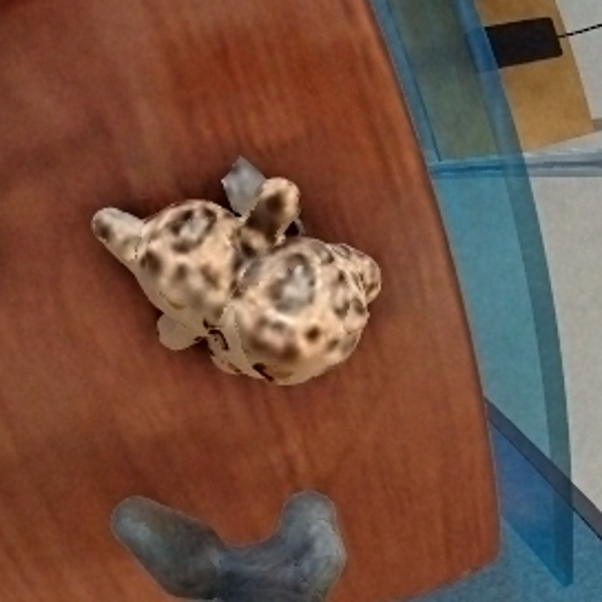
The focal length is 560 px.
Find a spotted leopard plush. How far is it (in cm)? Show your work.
Pixel: (304, 291)
Edge pixels: (167, 205), (337, 367)
Size in pixels = √((337 − 167)² + (367 − 205)²) = 235 px
Actual size ≈ 5.2 cm
Distance = focal length × actual size / size in pixels = 560 × 5.2 / 235 = 12.4 cm
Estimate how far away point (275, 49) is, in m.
0.133
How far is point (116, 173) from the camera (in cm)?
13.8
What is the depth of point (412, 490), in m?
0.164
